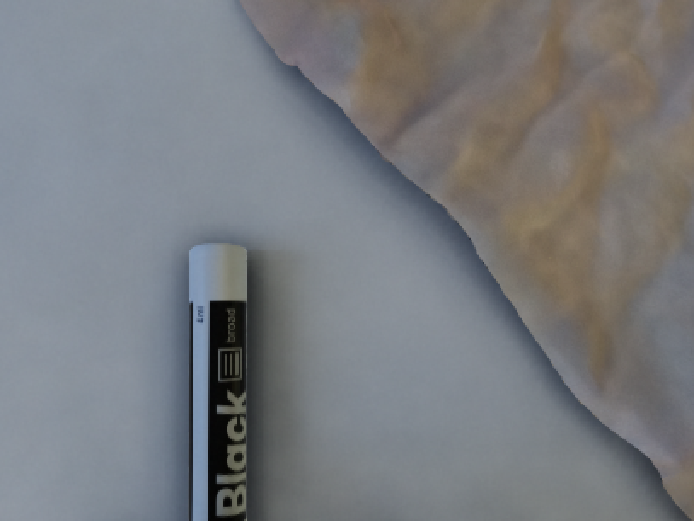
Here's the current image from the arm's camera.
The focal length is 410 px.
Could you estimate how far the marker seen at 224,426 is from the camera? A rough figure will do. 12 cm
Depth to pixel 505,380, please. A rough figure will do. 15 cm
Can you tell how far pixel 520,322 is from the camera? A rough figure will do. 16 cm
Compute the depth of pixel 648,108 in camera coordinates. A rough figure will do. 17 cm
